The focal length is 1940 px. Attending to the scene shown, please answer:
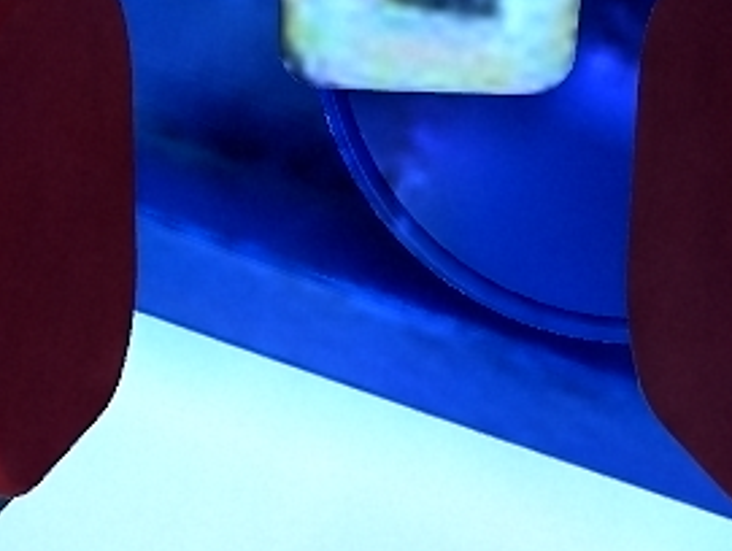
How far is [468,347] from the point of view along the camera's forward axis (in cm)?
21.1

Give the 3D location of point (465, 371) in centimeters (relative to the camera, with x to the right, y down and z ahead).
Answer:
(1.1, 1.0, 21.2)

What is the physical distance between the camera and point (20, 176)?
0.373ft

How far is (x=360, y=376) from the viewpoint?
21.2 cm

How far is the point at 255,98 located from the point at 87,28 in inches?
4.18

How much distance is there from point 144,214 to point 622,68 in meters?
0.053

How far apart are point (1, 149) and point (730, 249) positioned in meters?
0.044

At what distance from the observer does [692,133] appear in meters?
0.124

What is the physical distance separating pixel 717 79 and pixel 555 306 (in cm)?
8.3

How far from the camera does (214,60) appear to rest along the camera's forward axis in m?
0.229

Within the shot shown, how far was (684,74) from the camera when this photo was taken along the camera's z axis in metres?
0.126

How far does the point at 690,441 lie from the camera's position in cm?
12.6

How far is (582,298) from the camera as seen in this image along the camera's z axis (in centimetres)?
20.1

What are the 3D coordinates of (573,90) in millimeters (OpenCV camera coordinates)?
(21, -18, 195)

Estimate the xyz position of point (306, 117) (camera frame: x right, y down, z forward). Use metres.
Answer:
(-0.007, -0.019, 0.231)

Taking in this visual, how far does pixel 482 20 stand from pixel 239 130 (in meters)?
0.051

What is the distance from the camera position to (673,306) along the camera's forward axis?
129mm
